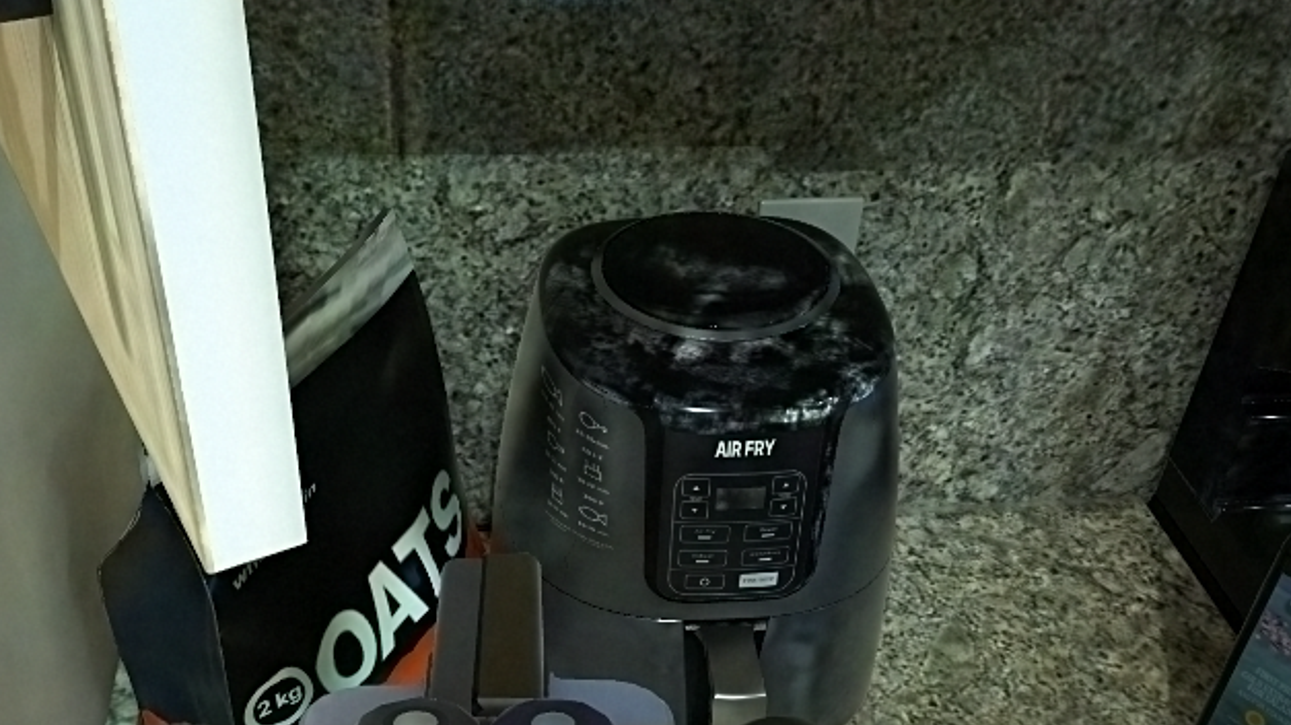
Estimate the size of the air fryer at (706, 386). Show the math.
Physical size ≈ 25.6 cm
Edges: (685, 619), (722, 212)
Size in pixels = √((722 − 685)² + (619 − 212)²) = 409 px
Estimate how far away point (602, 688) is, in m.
0.134
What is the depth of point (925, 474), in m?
1.114
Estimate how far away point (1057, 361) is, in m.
1.051
